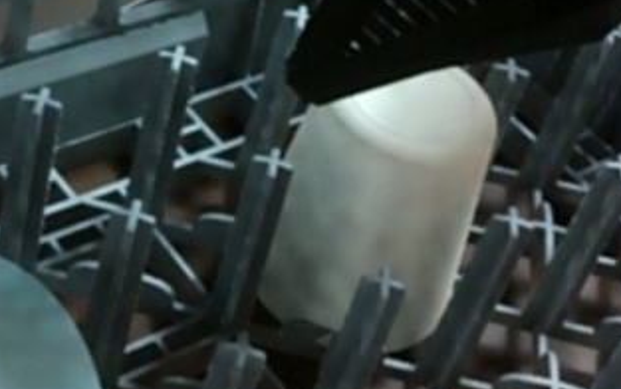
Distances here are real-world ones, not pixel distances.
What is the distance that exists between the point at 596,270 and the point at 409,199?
13.6 cm

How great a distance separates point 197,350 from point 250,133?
9.2cm

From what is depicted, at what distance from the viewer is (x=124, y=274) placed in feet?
1.303

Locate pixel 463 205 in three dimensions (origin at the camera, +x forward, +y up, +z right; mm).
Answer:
(439, -3, 48)

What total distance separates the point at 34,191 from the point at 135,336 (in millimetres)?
71

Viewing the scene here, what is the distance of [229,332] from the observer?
461mm

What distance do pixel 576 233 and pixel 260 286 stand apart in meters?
0.108

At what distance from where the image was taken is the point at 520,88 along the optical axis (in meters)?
0.477

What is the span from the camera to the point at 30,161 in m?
0.414

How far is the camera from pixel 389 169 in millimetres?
419

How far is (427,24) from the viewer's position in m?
0.330

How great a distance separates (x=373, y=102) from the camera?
428mm

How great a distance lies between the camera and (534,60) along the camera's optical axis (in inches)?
24.19

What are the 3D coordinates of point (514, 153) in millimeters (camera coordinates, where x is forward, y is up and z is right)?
(583, 18, 86)

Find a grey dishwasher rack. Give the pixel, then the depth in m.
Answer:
(225, 38), 0.547 m
